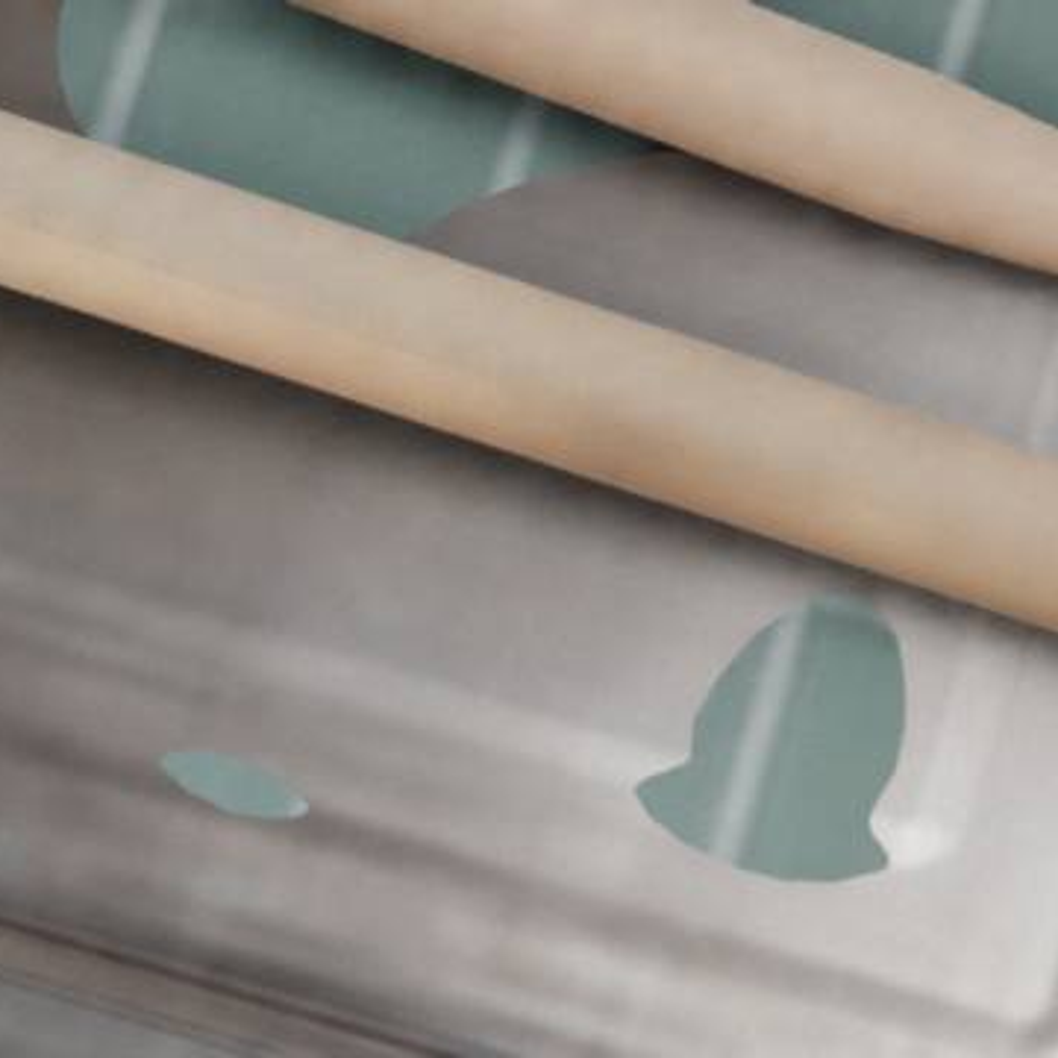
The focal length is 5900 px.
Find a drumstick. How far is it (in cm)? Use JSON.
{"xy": [648, 80], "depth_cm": 56.7}
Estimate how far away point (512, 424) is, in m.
0.553
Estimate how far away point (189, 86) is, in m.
0.582
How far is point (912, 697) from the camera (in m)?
0.564
